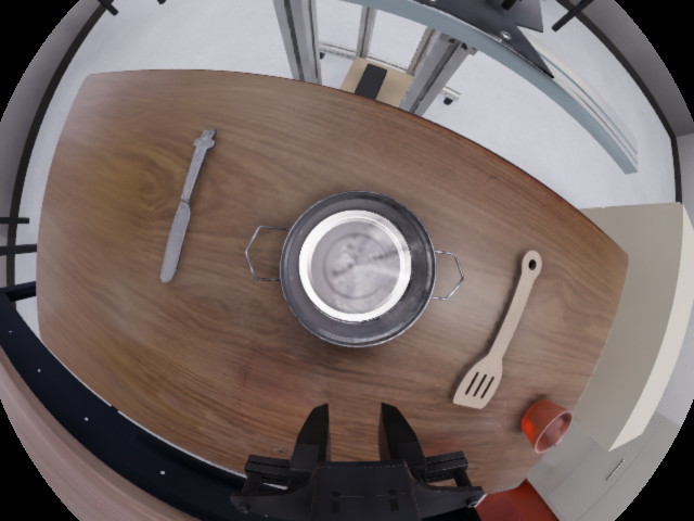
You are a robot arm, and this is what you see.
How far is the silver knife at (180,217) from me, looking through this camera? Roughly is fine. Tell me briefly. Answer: Roughly 17 cm.
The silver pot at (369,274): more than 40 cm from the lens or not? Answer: no
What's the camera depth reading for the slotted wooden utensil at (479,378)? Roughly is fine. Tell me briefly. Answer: Roughly 19 cm.
